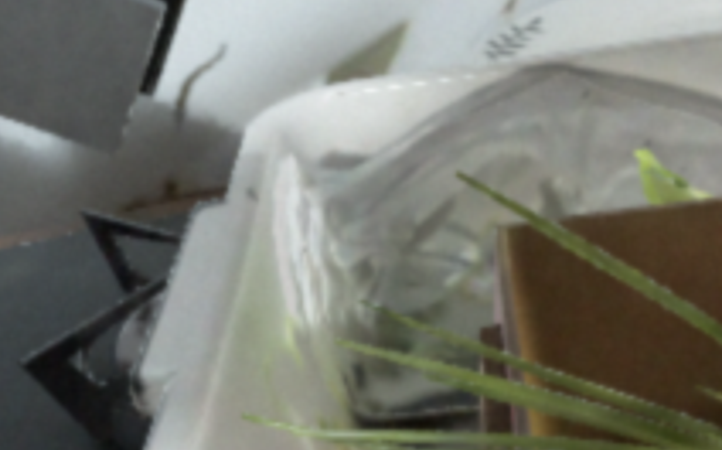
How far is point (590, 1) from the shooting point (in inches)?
25.29

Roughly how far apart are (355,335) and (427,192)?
6.3 centimetres

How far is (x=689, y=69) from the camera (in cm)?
39.0

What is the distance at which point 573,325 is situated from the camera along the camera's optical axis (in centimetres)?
27.5

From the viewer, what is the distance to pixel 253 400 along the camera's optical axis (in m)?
0.27

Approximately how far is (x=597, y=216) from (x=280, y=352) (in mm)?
91

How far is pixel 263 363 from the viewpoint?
28.3cm

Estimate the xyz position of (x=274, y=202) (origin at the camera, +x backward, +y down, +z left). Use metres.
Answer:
(-0.345, -0.007, 0.026)

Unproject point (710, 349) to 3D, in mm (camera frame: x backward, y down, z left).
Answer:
(-276, 31, -86)

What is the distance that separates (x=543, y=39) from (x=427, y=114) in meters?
0.23

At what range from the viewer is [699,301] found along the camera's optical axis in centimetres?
27.1

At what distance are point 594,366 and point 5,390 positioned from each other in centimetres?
33.2

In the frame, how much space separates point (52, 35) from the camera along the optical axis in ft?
0.52

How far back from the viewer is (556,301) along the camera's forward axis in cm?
27.3
